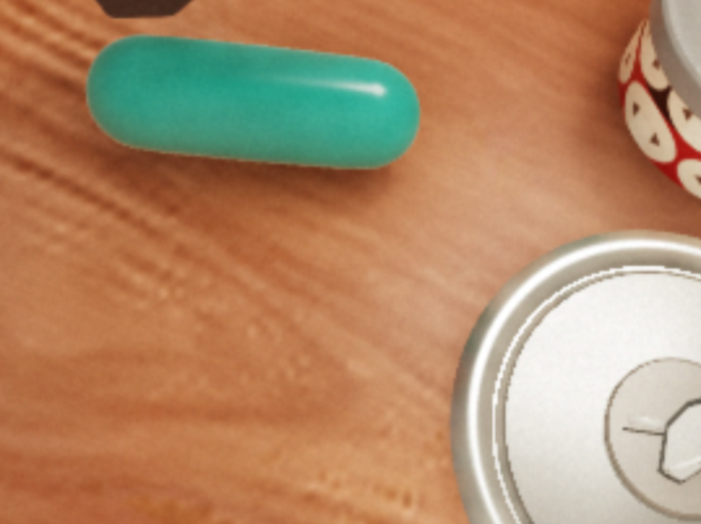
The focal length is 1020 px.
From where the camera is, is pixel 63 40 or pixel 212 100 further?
pixel 63 40

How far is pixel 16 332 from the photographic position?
0.706ft

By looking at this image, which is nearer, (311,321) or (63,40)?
(311,321)

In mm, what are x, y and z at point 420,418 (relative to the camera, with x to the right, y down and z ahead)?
(15, 33, 217)

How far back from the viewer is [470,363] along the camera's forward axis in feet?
0.725

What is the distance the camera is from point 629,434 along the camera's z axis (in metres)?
0.217

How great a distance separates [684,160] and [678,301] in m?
0.035

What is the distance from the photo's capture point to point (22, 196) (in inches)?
8.97

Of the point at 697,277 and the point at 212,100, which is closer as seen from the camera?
the point at 212,100

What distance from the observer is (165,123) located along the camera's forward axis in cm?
21.8

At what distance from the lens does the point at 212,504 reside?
0.672ft

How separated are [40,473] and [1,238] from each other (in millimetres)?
52

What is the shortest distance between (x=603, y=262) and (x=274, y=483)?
0.299ft

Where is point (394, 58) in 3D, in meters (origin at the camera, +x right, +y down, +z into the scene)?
(0.011, -0.051, 0.256)

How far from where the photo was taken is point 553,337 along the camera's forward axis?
0.743ft

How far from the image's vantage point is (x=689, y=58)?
0.728ft

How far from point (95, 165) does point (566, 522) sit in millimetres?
129
